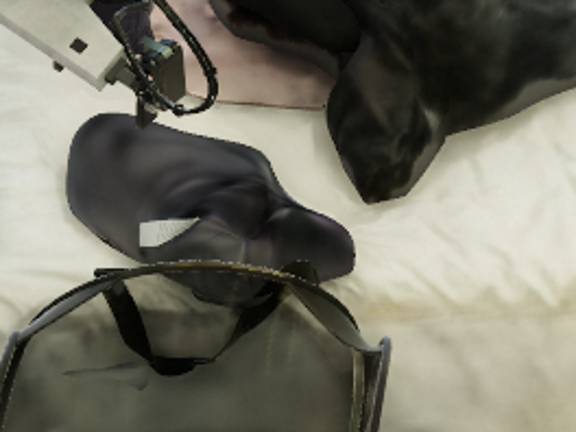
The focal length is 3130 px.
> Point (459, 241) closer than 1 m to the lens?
no
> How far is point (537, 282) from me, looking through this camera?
2.66 m
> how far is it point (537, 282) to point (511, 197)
0.09 m
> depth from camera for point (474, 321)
2.66 m
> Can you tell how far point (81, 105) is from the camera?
2.73 m
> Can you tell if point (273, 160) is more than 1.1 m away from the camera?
yes
